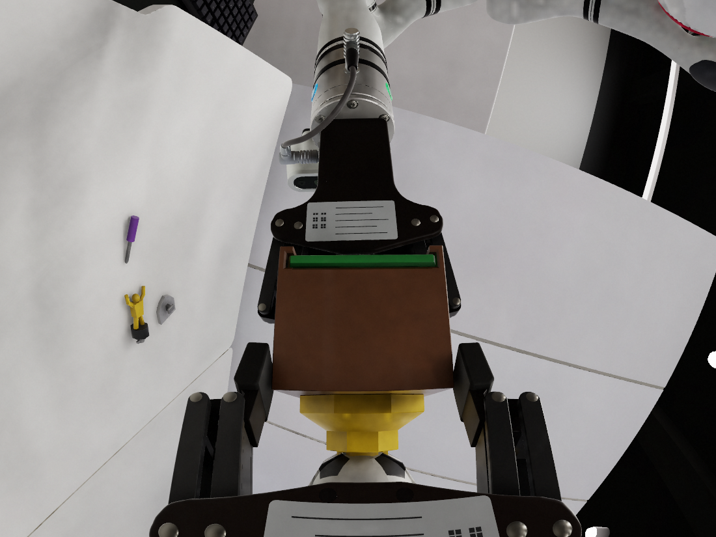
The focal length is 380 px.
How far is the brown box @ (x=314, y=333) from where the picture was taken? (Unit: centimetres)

12.1

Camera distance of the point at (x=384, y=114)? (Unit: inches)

9.0

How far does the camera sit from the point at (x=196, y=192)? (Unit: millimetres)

501

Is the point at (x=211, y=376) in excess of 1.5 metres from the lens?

No.

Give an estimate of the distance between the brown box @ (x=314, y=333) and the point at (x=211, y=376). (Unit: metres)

0.744

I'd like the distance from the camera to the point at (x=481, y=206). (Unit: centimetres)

71.3

